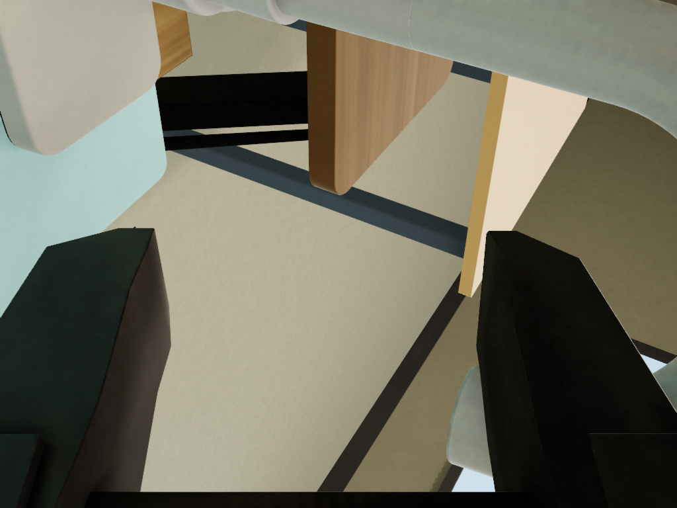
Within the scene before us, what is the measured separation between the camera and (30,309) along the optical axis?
0.103 meters

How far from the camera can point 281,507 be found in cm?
9.2

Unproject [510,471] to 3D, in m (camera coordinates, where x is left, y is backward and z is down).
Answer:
(-0.022, -0.102, 0.028)

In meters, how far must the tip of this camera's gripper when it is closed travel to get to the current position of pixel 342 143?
0.238

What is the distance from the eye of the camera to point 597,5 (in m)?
0.136

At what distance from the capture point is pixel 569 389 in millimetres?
93

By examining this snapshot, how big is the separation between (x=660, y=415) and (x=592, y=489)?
0.53 inches

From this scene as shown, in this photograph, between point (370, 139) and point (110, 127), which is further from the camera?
point (370, 139)

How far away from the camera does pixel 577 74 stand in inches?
5.48

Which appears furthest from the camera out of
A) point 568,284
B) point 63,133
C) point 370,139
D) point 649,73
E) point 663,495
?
point 370,139

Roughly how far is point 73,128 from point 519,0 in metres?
0.123

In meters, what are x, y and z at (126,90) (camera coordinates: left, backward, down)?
(0.059, -0.221, -0.046)

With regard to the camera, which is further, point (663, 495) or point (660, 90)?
point (660, 90)

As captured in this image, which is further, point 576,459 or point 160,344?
point 160,344

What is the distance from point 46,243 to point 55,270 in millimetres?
127

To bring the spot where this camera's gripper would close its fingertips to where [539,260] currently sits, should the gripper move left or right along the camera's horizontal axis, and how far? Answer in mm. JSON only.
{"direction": "right", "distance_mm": 30}

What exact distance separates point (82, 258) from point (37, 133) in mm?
101

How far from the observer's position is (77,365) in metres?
0.096

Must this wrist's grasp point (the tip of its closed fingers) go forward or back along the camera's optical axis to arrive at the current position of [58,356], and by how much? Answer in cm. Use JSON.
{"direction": "back", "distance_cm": 2.6}

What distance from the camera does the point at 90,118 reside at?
0.696 ft

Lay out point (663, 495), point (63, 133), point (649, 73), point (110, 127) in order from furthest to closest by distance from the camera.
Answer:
1. point (110, 127)
2. point (63, 133)
3. point (649, 73)
4. point (663, 495)

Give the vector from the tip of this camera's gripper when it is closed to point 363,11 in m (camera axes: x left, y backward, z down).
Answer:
(-0.007, -0.030, -0.051)

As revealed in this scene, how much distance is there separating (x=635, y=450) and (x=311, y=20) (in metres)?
0.111

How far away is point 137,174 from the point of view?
25.3cm

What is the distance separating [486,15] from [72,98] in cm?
11.3

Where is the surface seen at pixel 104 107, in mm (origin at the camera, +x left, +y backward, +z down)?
(63, -216, -40)

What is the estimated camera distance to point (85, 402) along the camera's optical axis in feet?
0.303
